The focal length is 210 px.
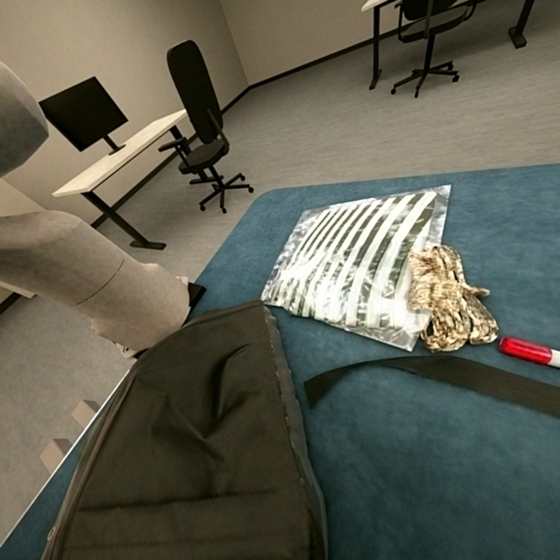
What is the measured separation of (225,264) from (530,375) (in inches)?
18.71

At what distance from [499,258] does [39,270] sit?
0.58 meters

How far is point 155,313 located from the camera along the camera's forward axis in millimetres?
358

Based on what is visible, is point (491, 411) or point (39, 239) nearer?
point (491, 411)

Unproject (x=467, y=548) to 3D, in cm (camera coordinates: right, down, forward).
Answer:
(14.8, 21.3, 16.5)

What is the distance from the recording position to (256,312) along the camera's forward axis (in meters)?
0.32

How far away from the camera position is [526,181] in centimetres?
34.0

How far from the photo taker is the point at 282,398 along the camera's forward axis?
0.756 feet

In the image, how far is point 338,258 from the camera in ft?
1.13

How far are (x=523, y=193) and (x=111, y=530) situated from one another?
26.34 inches

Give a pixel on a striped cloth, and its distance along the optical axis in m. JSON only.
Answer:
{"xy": [365, 252], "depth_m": 0.332}

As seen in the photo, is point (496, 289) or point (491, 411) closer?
point (491, 411)

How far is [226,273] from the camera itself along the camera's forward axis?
453 millimetres

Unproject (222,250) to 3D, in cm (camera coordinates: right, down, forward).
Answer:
(-13.9, -7.2, 50.6)

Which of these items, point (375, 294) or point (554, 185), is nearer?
point (375, 294)

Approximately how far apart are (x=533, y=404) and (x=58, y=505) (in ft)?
1.92

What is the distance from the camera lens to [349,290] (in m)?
0.30

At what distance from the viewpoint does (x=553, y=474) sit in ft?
0.56
